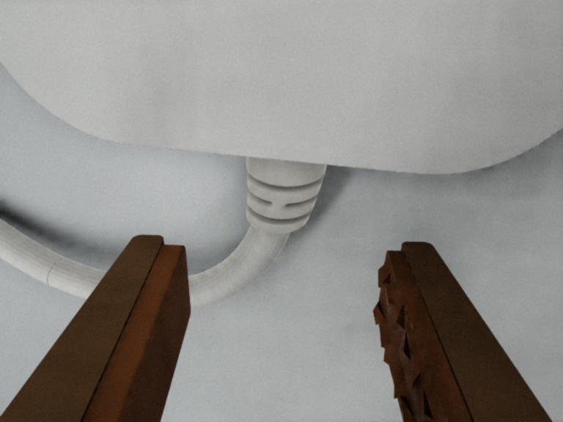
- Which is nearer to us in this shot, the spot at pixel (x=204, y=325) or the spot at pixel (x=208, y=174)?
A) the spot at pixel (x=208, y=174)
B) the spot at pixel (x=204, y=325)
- A
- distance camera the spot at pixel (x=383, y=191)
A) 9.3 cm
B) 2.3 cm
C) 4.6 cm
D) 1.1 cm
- A
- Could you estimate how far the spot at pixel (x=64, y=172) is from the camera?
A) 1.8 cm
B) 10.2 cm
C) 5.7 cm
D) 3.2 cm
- B
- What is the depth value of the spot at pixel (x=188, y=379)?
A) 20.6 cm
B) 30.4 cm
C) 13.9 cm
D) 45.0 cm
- C
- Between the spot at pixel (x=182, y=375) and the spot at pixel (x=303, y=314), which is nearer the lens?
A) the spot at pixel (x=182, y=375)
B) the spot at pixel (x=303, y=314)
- B
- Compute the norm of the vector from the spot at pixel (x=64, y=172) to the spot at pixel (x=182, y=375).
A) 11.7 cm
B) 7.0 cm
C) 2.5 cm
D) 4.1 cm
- B
